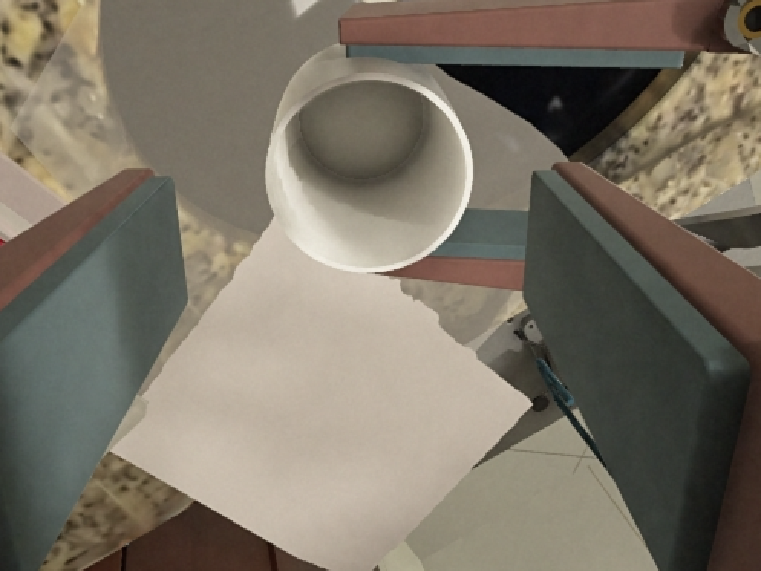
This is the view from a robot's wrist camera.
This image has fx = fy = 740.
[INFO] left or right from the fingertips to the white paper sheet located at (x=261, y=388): Left.
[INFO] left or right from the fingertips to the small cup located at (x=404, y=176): Right.
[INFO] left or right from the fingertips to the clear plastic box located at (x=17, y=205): Left.
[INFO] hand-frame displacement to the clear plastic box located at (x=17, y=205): 14.3 cm left / 5.0 cm down / 19.4 cm forward.
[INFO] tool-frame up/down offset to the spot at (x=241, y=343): 15.1 cm down.
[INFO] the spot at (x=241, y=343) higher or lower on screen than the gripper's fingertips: Lower.
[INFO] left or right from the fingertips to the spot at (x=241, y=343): Left.
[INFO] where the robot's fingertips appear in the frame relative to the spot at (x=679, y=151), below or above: Below.
